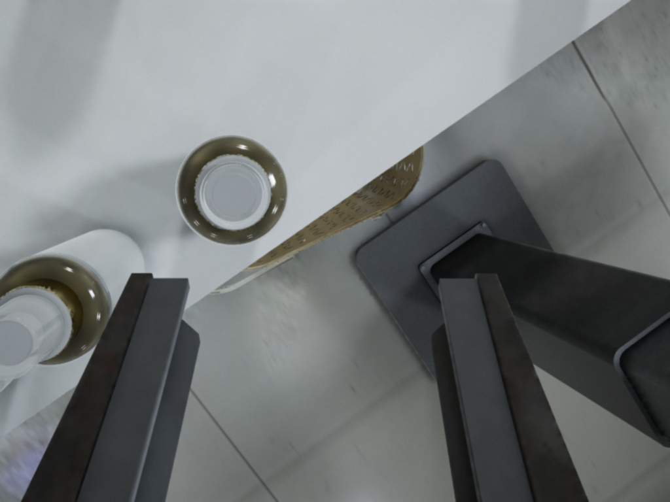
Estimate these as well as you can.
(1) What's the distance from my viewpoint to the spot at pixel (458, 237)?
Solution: 1531 mm
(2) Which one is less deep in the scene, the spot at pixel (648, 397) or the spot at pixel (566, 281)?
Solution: the spot at pixel (648, 397)
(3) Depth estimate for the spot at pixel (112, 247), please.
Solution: 294 mm
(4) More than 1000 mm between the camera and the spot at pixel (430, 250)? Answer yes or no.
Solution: yes
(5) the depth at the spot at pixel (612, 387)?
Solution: 859 mm
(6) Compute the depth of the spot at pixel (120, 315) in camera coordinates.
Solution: 123 mm
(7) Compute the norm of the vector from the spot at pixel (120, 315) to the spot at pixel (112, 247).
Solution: 183 mm
